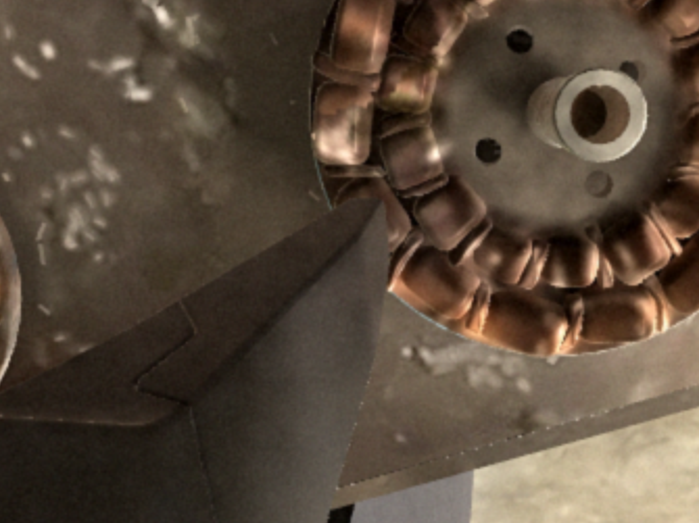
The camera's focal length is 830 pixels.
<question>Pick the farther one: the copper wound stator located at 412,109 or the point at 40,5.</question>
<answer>point at 40,5</answer>
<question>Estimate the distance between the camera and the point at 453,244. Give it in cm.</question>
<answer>22</answer>
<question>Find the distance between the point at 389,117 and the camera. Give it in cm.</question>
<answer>22</answer>
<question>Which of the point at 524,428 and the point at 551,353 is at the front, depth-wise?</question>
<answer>point at 551,353</answer>
